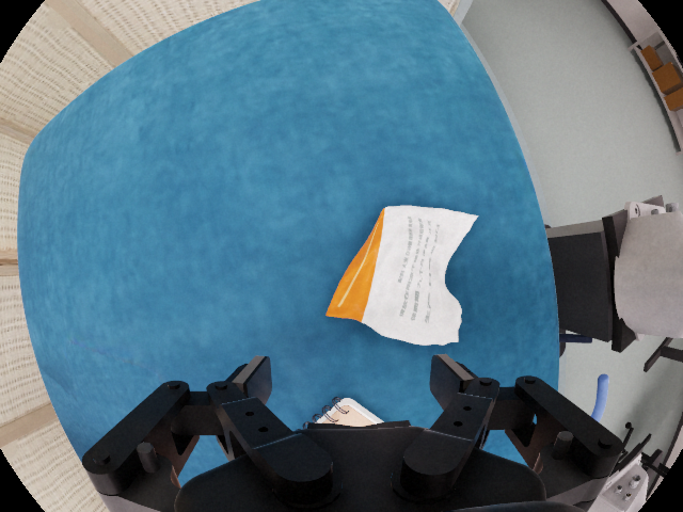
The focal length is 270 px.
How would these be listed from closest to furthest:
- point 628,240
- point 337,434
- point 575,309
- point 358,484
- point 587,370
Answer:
point 358,484 → point 337,434 → point 628,240 → point 575,309 → point 587,370

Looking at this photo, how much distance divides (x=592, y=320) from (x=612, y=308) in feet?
0.113

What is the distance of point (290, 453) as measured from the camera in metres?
0.045

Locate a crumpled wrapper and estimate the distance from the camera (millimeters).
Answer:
(398, 292), 171 millimeters

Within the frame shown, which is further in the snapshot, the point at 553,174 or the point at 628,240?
the point at 553,174

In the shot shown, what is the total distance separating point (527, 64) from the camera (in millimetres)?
976

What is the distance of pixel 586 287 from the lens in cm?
24.4

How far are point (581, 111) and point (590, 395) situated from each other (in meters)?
1.667

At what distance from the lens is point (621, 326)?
19.0cm

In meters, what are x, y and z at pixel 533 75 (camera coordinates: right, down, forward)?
(1.045, -0.987, 0.974)

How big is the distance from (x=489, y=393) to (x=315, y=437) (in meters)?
0.062

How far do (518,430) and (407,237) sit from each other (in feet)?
0.434

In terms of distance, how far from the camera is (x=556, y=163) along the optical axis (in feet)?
3.165

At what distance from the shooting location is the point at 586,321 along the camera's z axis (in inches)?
9.74

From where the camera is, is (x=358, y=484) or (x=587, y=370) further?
(x=587, y=370)

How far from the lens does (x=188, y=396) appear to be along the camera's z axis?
3.12 inches

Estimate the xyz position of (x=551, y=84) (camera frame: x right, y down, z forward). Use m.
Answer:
(1.182, -0.965, 0.975)

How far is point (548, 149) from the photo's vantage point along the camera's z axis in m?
0.966
